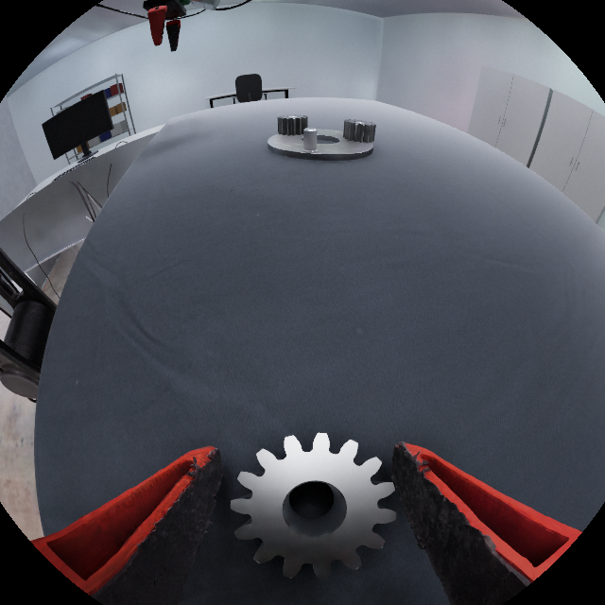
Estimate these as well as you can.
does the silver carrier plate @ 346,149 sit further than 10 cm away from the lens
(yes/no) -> Yes.
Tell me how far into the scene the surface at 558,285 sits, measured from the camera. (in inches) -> The camera is 5.1 in from the surface at 558,285.
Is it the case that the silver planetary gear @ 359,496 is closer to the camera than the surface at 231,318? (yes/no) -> Yes.
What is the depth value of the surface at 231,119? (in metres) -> Approximately 0.455 m.
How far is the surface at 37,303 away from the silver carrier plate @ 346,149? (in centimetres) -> approx 58.4 cm
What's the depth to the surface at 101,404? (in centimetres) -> Roughly 8.1 cm from the viewpoint.
